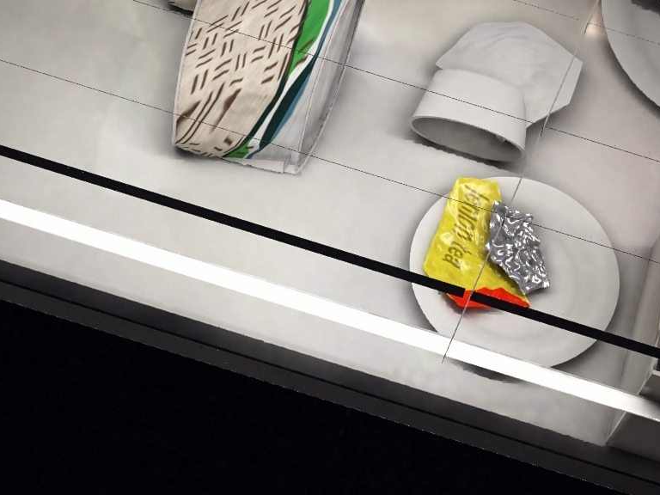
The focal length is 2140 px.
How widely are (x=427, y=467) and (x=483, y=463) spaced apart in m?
0.06

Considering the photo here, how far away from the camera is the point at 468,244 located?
1531mm

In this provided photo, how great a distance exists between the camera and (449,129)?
5.185ft

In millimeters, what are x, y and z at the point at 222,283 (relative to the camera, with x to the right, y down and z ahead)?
(-71, 23, 1402)

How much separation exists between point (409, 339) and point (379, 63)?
28.5cm

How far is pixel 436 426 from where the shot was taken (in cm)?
149.9

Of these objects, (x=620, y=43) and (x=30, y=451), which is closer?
(x=620, y=43)

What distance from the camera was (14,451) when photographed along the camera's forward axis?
6.602 ft

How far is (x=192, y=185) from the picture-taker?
1.54m

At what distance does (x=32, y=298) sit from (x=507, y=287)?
0.34 meters

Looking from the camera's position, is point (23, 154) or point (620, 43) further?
point (620, 43)

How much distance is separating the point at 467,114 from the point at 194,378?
351mm

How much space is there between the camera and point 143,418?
1847 mm

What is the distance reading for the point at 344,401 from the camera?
4.940 ft

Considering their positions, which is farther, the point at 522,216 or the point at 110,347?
the point at 110,347

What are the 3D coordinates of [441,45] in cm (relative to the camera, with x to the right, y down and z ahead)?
(8.4, -15.3, 161.7)

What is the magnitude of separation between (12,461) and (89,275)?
1.926 feet

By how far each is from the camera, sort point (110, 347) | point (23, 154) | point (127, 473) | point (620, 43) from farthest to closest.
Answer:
point (127, 473)
point (110, 347)
point (620, 43)
point (23, 154)

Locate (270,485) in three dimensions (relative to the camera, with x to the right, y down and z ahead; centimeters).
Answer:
(-5.3, 21.2, 190.3)

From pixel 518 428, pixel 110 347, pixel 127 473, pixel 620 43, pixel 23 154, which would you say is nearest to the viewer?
pixel 23 154

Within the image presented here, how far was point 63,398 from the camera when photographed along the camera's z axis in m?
1.86

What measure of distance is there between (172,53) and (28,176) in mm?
148

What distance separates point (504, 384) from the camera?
1.50 m
